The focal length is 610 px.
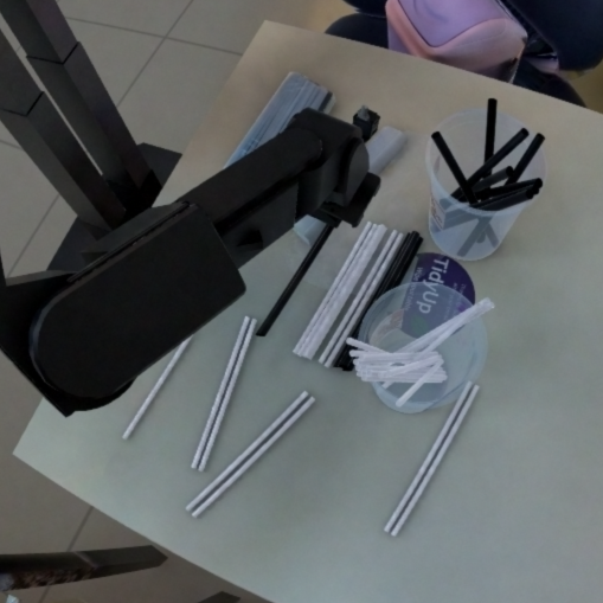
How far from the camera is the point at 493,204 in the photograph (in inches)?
25.75

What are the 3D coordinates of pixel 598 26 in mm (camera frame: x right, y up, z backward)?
(606, 512, -1015)

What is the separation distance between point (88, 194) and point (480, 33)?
690 mm

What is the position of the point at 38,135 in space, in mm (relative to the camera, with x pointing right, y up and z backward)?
(-357, 221, -746)

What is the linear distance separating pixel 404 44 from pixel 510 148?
0.45 meters

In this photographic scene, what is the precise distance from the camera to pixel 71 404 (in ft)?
1.32

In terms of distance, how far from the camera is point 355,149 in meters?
0.57

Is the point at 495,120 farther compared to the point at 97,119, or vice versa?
the point at 97,119

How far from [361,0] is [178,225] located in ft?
3.29

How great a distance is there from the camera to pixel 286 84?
0.86m

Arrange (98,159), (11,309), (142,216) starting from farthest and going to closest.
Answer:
(98,159)
(142,216)
(11,309)

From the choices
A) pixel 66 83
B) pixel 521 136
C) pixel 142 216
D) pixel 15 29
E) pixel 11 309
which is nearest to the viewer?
pixel 11 309

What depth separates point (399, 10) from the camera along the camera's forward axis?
0.95 m

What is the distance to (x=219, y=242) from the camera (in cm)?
44.7

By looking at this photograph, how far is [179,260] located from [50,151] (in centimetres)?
47.8

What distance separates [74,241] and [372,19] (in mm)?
911

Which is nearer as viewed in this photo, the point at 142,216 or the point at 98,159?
the point at 142,216

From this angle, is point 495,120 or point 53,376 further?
point 495,120

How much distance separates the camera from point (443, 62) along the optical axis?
36.22 inches

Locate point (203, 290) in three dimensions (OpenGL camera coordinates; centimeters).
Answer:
(-7.2, 0.7, -44.0)

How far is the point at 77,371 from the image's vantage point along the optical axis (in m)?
0.39

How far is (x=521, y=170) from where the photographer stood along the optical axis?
2.150ft

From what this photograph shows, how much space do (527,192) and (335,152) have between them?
221 millimetres
